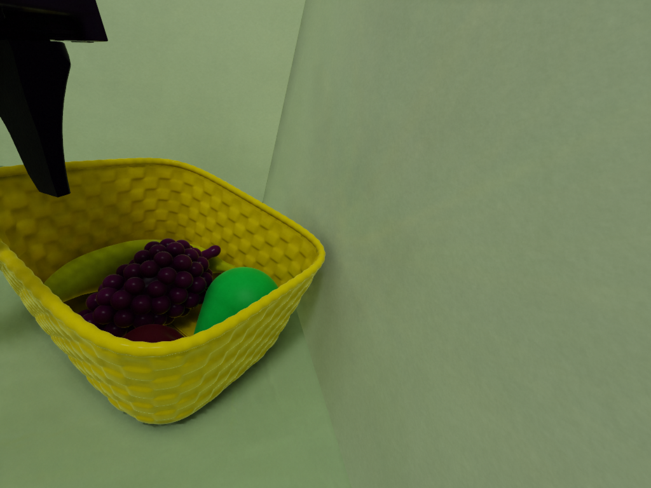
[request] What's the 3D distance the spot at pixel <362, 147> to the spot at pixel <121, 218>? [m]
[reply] 0.247m.
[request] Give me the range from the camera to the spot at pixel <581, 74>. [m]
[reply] 0.103m.
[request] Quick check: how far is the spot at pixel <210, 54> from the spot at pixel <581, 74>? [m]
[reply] 0.433m.
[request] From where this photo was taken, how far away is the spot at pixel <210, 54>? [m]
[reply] 0.411m.
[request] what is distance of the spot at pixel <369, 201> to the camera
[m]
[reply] 0.220m.
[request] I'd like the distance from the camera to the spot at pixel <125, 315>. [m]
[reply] 0.228m.
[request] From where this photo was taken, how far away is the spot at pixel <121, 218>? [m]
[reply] 0.311m.
